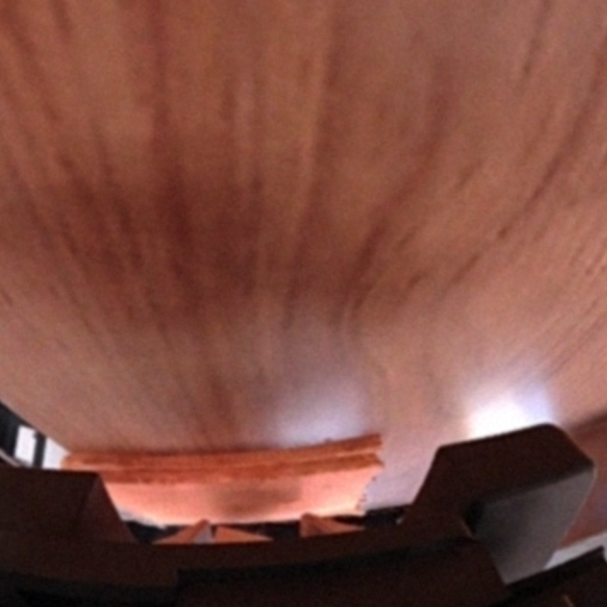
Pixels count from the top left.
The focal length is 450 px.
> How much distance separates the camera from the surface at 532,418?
0.140 metres
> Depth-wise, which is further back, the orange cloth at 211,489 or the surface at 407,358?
the orange cloth at 211,489
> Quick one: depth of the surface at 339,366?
0.085 metres
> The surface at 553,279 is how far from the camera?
0.069 metres
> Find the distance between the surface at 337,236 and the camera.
0.055 metres
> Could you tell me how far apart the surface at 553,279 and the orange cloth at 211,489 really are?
0.110 metres
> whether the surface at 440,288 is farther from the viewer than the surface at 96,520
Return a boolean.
true
